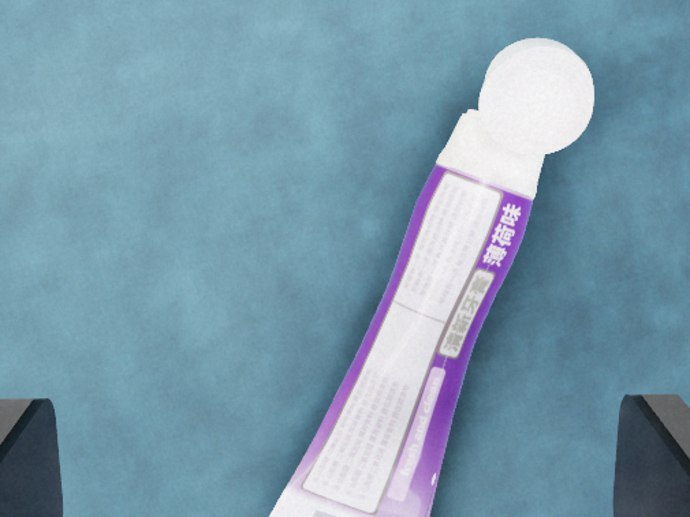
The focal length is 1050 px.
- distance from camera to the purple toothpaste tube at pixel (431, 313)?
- 12.7 inches
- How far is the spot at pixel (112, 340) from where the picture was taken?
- 13.8 inches
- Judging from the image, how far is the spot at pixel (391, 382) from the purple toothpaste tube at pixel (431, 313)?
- 1.0 inches
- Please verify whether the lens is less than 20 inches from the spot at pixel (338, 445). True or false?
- True
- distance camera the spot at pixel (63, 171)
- 13.6 inches
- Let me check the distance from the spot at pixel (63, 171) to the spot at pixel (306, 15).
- 3.7 inches
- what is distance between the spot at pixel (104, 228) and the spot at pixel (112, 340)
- 1.5 inches
